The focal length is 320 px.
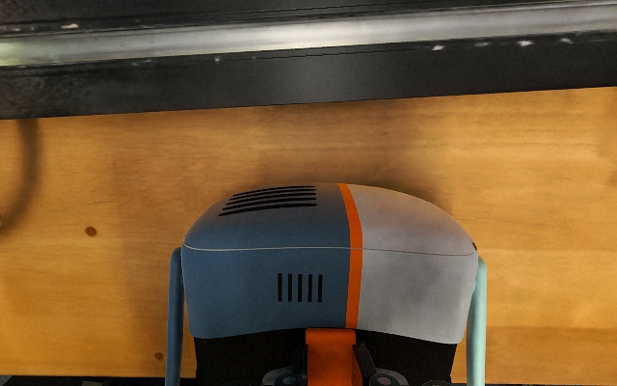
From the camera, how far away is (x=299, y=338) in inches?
6.58

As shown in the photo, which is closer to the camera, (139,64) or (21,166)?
(139,64)

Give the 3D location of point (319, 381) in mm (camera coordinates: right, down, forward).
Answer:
(6, 96, 165)

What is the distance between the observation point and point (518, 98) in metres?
0.226

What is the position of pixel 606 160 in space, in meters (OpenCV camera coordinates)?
(0.222, -0.024, 0.240)

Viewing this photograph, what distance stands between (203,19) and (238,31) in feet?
0.061

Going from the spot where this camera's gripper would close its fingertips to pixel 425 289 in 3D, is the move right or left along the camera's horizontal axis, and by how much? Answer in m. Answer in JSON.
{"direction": "right", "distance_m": 0.048}

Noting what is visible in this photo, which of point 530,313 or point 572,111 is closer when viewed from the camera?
point 572,111

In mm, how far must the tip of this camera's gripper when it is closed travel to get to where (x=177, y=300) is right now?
92

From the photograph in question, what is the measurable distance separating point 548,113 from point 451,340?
0.567 ft

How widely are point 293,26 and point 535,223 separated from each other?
0.236m

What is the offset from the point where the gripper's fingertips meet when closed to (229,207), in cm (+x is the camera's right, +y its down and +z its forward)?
(-5.8, -7.7, 2.1)

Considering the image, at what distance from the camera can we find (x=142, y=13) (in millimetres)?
159

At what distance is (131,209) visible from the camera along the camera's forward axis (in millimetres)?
254

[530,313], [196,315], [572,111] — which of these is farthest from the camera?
[530,313]

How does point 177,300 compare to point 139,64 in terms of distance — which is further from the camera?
point 177,300

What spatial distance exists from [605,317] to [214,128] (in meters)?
0.369

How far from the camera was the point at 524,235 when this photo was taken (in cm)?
26.0

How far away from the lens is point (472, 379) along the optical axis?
0.637ft

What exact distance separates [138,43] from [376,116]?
0.503 feet

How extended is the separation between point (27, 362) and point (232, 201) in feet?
0.926

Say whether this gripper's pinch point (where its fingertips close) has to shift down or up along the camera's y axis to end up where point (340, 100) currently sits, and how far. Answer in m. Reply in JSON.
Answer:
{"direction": "up", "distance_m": 0.135}

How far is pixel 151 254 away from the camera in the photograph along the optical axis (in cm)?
26.6

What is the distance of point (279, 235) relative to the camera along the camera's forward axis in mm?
159

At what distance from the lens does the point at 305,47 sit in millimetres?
164

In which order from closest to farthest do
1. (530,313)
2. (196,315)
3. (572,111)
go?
(196,315)
(572,111)
(530,313)

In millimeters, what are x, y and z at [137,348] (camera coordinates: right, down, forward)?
(-158, 144, 297)
